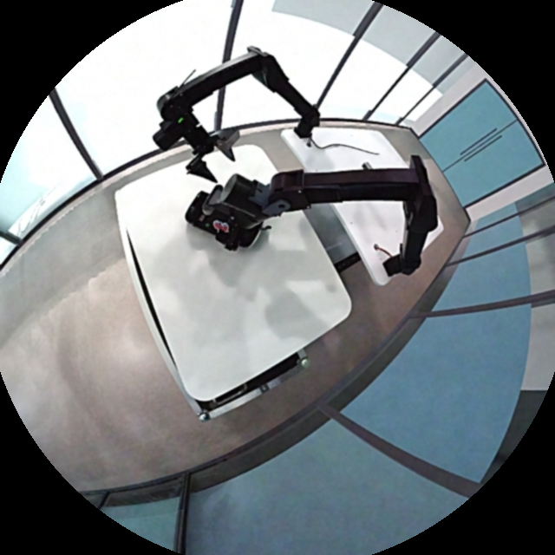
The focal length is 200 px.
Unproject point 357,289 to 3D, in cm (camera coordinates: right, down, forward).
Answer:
(61.4, 9.0, 146.3)

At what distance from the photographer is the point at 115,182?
110.8 centimetres

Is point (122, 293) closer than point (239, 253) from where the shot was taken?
No

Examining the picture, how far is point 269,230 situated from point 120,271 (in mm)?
1082

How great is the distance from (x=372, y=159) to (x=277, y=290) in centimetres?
74.8

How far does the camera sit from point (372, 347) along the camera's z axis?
1.402 m

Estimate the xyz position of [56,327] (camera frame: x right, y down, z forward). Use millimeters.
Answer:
(-1584, 358, 785)

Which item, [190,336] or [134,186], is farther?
[134,186]

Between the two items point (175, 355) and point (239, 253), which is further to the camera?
point (239, 253)

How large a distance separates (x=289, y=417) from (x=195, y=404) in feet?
2.629

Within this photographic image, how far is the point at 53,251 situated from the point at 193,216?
61.59 inches

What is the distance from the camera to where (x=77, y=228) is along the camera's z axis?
96.0 centimetres

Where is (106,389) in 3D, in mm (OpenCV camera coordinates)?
(-1122, 736, 835)

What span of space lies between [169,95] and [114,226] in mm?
1215

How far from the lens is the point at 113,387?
858mm

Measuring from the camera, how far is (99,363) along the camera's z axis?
862 mm

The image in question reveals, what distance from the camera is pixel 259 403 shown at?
1.106 m

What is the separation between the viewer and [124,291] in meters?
1.017

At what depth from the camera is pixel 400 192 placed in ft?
0.843

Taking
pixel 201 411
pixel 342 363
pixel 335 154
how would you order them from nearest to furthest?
pixel 201 411 → pixel 335 154 → pixel 342 363

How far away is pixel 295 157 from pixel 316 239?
4.403ft

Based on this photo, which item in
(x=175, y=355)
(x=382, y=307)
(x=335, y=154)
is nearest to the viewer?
(x=175, y=355)

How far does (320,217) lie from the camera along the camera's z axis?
92.6cm
